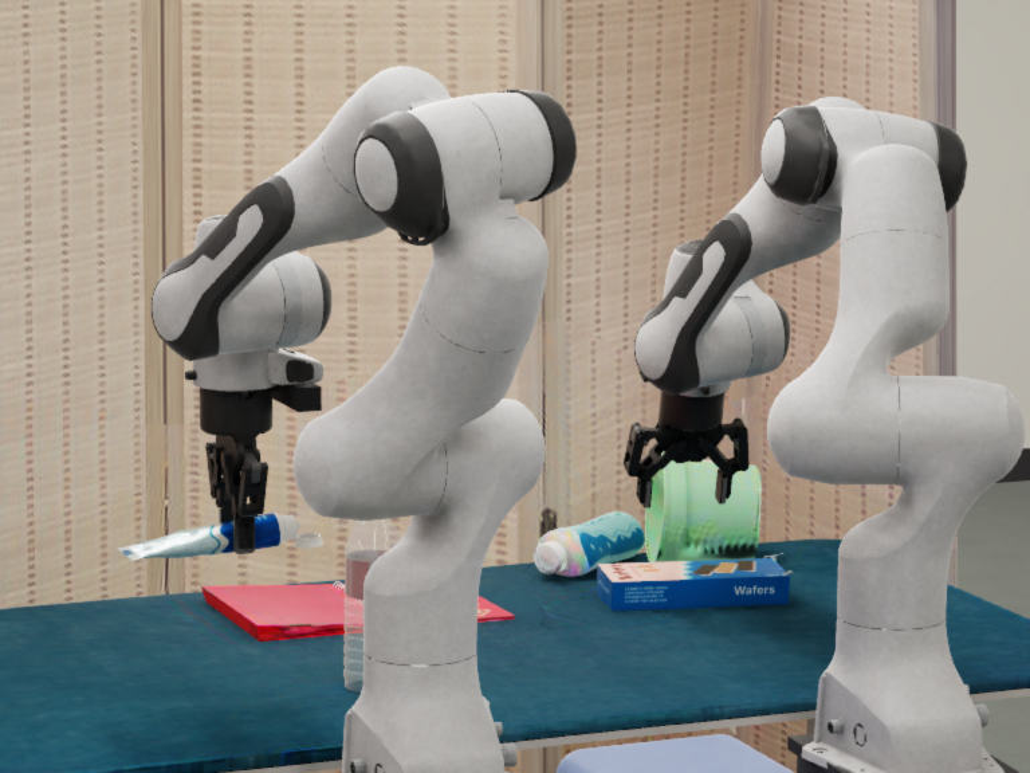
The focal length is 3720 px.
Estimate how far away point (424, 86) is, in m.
3.467
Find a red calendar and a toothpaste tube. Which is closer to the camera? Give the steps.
Red calendar: pixel (291, 603), depth ≈ 437.4 cm
Toothpaste tube: pixel (217, 533), depth ≈ 383.6 cm
Comparison: 383.6 < 437.4
Closer to the camera: toothpaste tube
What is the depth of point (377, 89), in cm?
346.0
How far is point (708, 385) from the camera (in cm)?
430.8
